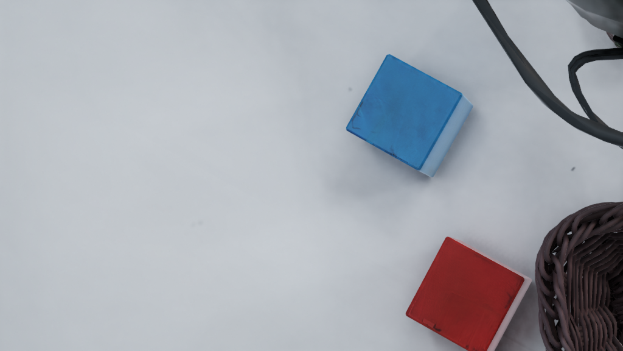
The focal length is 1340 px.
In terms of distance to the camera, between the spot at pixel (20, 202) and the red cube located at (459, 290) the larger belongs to the spot at pixel (20, 202).
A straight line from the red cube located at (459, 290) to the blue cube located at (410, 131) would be 3.6 inches long.
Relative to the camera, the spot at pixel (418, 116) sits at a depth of 29.4 inches.
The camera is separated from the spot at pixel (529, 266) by 30.5 inches.
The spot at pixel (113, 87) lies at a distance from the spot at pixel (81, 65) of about 1.1 inches.
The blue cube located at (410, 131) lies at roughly 29.5 inches from the camera.
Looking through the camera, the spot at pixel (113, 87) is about 33.4 inches away.
